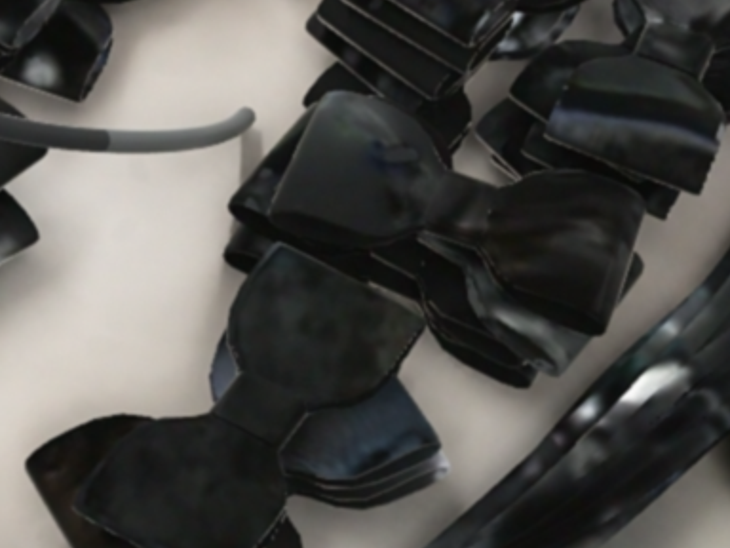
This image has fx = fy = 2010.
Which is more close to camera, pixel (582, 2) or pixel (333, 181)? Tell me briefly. Closer: pixel (333, 181)
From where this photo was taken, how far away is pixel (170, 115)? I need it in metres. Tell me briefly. I'd estimate 0.418 m.
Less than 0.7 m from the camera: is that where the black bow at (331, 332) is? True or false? True.
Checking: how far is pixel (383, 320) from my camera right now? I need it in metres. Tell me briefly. I'd estimate 0.353 m.
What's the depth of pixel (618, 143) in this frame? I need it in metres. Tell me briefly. Looks like 0.378 m.
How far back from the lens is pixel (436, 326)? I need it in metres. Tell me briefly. 0.385 m, roughly.
